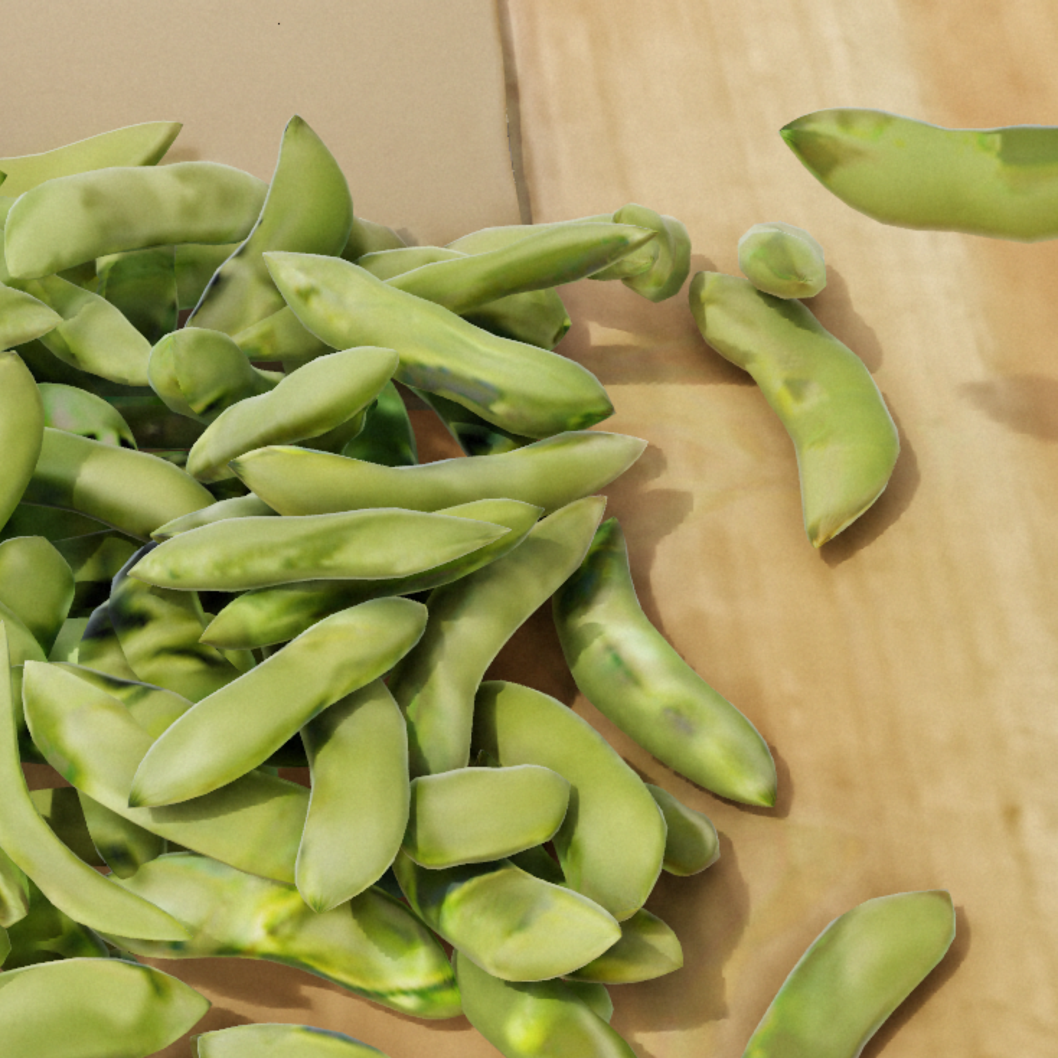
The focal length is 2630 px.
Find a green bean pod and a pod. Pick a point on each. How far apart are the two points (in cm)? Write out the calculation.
Green bean pod: pixel (913, 941), depth ~ 32.5 cm
Pod: pixel (304, 682), depth ~ 31.8 cm
Offset in the image plane ~ 8.2 cm
Depth offset = 32.5 - 31.8 = 0.7 cm
Distance = sqrt(offset in the image plane**2 + depth offset**2) = sqrt(8.2**2 + 0.7**2) = 8.2 cm
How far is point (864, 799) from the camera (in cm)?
35.2
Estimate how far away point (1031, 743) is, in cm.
35.8
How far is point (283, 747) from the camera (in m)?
0.33
